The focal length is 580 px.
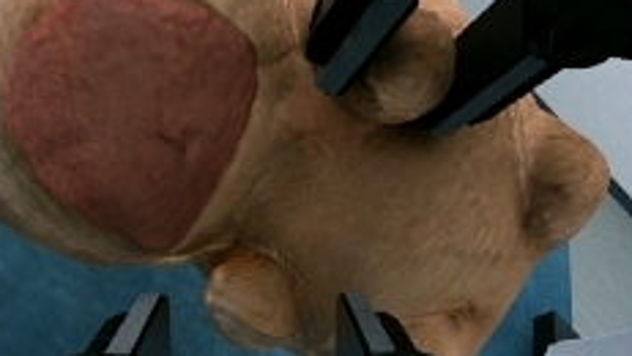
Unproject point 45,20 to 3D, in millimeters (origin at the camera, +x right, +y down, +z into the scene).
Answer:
(-63, -36, 131)

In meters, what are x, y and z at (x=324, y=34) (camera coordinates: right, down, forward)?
(0.001, -0.032, 0.131)

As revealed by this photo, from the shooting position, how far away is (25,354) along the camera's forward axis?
0.264 meters

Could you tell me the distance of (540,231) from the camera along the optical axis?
18.4cm

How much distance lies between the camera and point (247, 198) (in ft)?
0.575

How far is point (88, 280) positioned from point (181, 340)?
0.063 meters

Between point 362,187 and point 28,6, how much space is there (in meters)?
0.096

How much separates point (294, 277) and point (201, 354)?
0.587 feet

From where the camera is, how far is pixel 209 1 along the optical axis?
0.138 m

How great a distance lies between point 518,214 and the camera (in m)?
0.181

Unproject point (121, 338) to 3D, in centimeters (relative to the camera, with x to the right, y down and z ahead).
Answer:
(-4.1, 3.4, 11.8)

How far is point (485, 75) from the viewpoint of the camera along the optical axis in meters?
0.133

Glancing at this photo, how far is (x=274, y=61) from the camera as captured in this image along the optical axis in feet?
0.529

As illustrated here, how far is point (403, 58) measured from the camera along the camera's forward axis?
0.445 ft

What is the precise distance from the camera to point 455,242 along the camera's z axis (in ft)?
0.562

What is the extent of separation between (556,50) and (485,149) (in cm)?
4.9

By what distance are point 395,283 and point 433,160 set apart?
0.038m

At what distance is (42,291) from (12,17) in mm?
193
